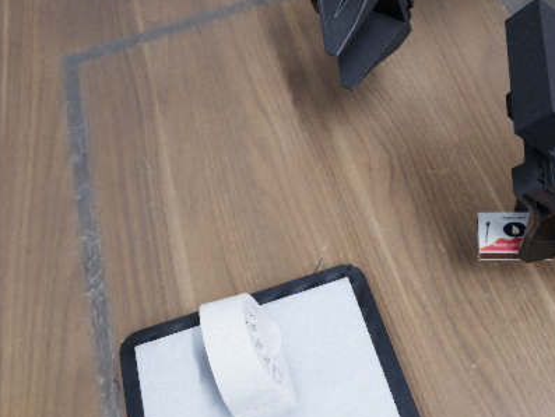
(1) Camera-to-white timer at 262,395 range?
Solution: 54.3 centimetres.
(2) What depth would a depth sensor at the camera report for the spot at 415,388?
Solution: 58.1 centimetres.
(3) which one closer to camera, the spot at 288,343 or the spot at 320,161?
Solution: The spot at 288,343.
(4) How much farther from the camera is the spot at 24,188 than the spot at 509,269?
Solution: 16.3 centimetres.
